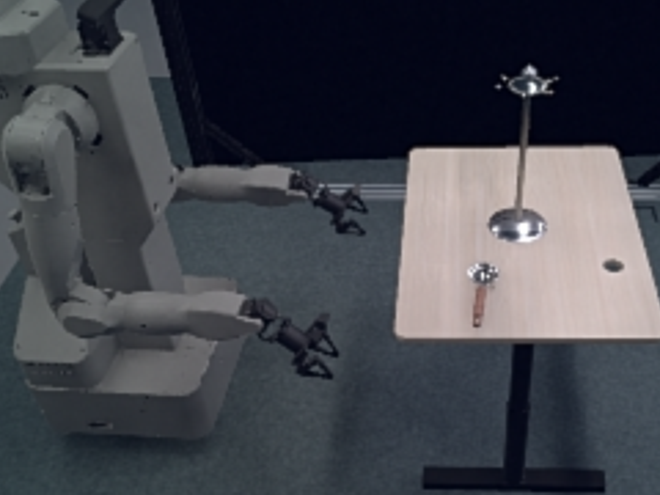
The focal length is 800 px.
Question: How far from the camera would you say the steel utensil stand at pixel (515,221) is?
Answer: ~200 cm

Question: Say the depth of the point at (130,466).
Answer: ~233 cm

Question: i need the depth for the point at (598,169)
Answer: ~219 cm

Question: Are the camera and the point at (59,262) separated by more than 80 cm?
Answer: yep

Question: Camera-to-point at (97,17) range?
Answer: ~173 cm

